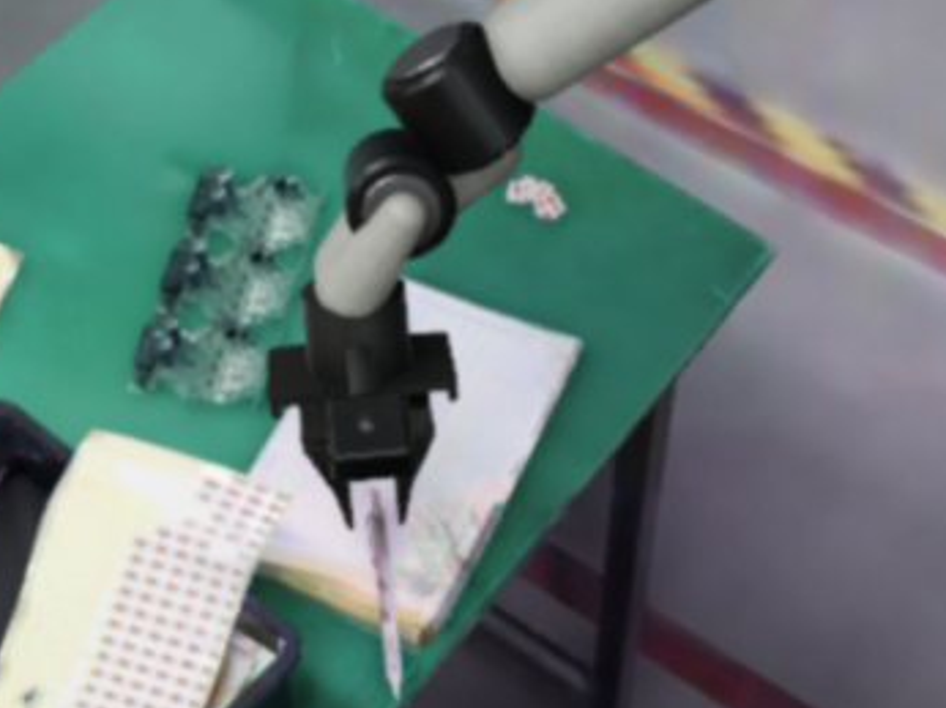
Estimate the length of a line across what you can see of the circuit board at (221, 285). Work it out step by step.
Physical size: about 8.2 cm
Edges: (167, 268), (289, 307)
Apparent size = sqrt((289 - 167)^2 + (307 - 268)^2) = 128 px
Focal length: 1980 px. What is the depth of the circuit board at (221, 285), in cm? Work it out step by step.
Depth = focal length * physical size / apparent size = 1980 * 8.2 / 128 = 126.8 cm
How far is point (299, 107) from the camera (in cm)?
133.9
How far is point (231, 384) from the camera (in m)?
1.211
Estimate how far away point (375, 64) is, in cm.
136.3
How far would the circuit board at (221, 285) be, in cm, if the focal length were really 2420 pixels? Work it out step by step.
Depth = focal length * physical size / apparent size = 2420 * 8.2 / 128 = 155.0 cm
